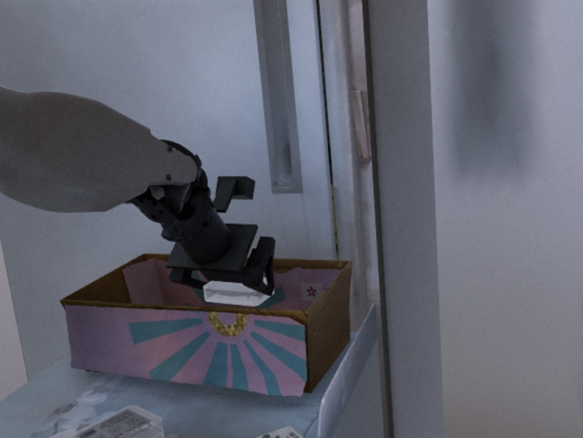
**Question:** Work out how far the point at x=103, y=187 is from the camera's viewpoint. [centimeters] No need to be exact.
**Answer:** Around 63 cm.

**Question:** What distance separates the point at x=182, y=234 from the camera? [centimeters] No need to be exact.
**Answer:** Around 73 cm.

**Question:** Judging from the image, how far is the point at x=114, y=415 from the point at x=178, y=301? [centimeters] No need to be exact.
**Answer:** Around 29 cm.

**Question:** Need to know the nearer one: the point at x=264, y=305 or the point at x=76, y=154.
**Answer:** The point at x=76, y=154.

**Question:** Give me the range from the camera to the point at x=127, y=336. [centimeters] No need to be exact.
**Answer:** Around 82 cm.

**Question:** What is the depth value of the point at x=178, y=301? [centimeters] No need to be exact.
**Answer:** Around 99 cm.

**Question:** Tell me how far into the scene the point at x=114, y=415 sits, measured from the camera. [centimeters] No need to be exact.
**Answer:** Around 72 cm.

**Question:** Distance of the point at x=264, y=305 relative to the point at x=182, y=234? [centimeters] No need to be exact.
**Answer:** Around 24 cm.

